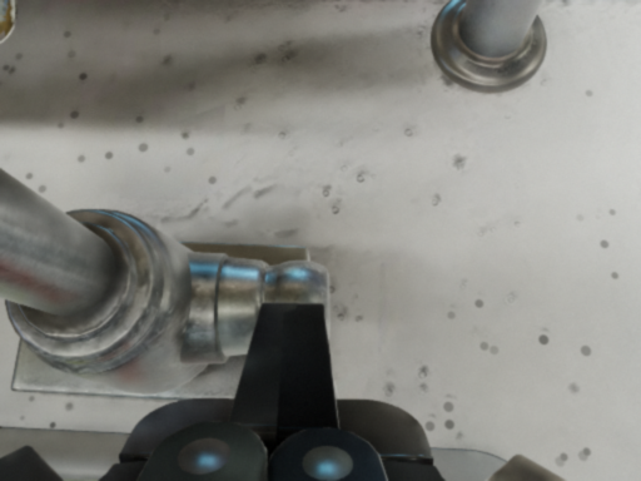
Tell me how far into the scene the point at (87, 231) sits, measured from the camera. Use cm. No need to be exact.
11
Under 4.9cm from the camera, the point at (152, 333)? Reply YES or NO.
NO.
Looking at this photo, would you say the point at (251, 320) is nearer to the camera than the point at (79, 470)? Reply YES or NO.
YES.
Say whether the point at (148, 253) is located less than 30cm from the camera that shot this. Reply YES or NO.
YES.
